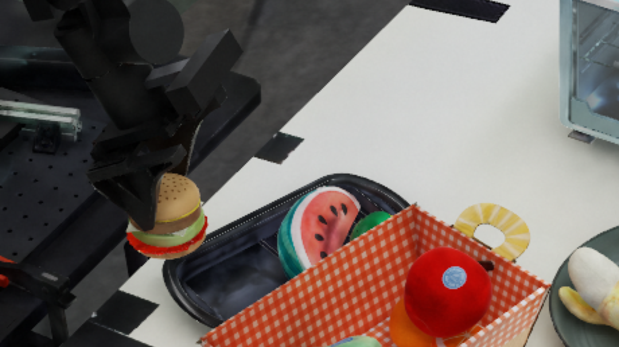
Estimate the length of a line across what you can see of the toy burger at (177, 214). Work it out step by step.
Physical size ≈ 7.8 cm
Edges: (145, 255), (198, 189)
Apparent size = √((198 - 145)² + (255 - 189)²) = 85 px
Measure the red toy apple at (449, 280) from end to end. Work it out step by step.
Physical size ≈ 8.1 cm
Edges: (439, 337), (456, 248)
Apparent size = √((456 - 439)² + (337 - 248)²) = 91 px
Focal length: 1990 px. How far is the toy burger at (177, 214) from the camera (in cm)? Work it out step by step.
Depth = focal length × physical size / apparent size = 1990 × 7.8 / 85 = 182.6 cm
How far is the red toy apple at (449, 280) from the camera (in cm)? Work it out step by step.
Depth = focal length × physical size / apparent size = 1990 × 8.1 / 91 = 177.1 cm
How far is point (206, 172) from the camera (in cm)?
337.9
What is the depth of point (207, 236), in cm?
196.4
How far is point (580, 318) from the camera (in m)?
1.867
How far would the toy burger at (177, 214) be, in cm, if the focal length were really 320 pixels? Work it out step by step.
Depth = focal length × physical size / apparent size = 320 × 7.8 / 85 = 29.4 cm
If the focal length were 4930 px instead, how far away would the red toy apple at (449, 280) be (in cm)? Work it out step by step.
Depth = focal length × physical size / apparent size = 4930 × 8.1 / 91 = 438.8 cm
